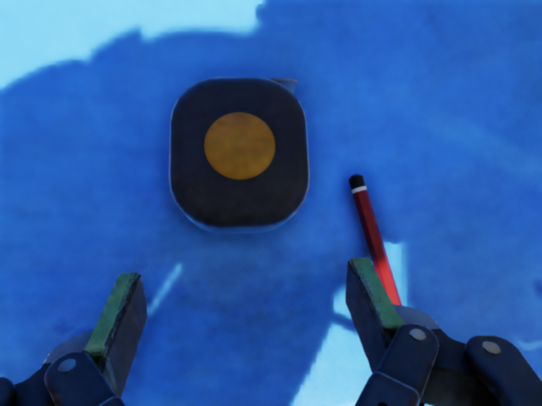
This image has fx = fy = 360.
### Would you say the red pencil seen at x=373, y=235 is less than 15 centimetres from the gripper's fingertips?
Yes

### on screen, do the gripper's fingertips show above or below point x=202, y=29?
Below

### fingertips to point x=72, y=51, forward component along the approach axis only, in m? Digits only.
0.076

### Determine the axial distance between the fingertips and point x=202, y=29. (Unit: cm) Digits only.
9.1

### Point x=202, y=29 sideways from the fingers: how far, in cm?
left by 1.9

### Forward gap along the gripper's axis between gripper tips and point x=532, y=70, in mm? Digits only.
60

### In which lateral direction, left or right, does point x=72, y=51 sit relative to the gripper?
left

